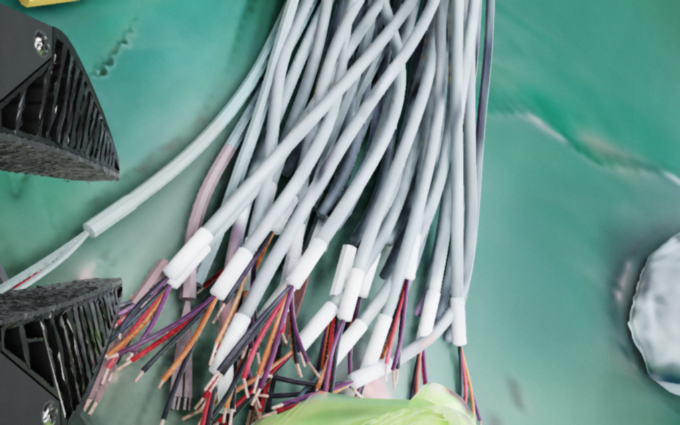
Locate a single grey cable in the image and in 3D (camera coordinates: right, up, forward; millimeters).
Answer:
[261, 62], at (-41, 79, 380)

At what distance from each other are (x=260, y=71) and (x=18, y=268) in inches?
6.15

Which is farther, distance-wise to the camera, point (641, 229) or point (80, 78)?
point (641, 229)

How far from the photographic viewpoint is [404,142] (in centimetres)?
37.9

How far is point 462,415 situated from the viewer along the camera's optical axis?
0.675 feet

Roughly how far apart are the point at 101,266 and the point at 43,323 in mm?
174

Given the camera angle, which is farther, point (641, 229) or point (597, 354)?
point (641, 229)

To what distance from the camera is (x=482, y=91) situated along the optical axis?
42.7 centimetres

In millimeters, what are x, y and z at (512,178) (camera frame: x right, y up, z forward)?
(109, 22, 455)

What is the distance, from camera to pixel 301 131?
35.3 cm

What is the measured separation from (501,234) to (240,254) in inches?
7.12

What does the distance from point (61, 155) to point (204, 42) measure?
0.236 meters

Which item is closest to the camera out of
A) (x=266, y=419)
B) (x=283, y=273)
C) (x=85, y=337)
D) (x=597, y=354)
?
(x=85, y=337)

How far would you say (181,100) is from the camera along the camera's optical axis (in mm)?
357

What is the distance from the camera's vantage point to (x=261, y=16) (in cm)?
40.0

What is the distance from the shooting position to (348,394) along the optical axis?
0.349m

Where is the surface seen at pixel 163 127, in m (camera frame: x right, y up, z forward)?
(-0.085, 0.041, 0.348)

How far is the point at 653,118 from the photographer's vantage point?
0.553m
